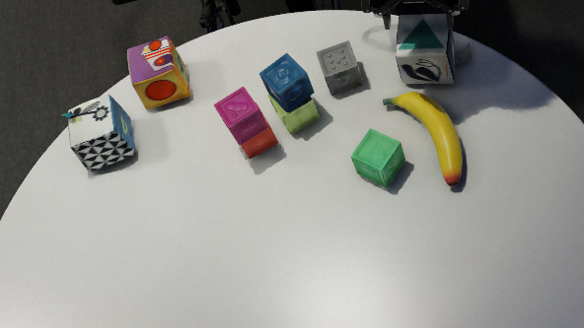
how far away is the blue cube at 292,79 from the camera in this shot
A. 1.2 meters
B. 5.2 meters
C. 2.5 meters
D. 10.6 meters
A.

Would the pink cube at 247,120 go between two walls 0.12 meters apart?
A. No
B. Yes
B.

